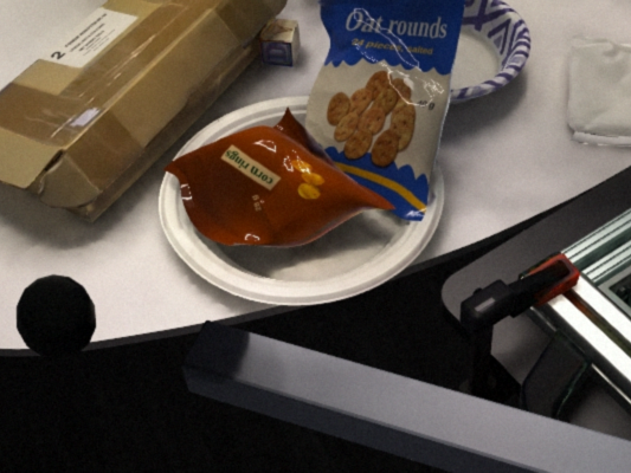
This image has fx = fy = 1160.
Query: Depth to the surface at [398, 305], please.
Result: around 182.7 centimetres
Query: What distance separates the surface at [398, 305] from the orange-brown snack bag at [248, 187]?
Result: around 97.7 centimetres
Query: What's the as-the-crow-flies distance from the small block at [283, 45] to the surface at [500, 92]?
Result: around 19.5 centimetres
Query: How far is the surface at [221, 86] from the surface at [94, 213]?
Result: around 17.3 centimetres
Query: Between the small block at [283, 45] and the orange-brown snack bag at [248, 187], which is nearer the lens?
Result: the orange-brown snack bag
Query: which of the surface at [604, 303] and the surface at [221, 86] does the camera see from farther away
Result: the surface at [221, 86]
Query: Please tell me the depth of the surface at [133, 136] as seen from the camera.
Result: around 91.9 centimetres
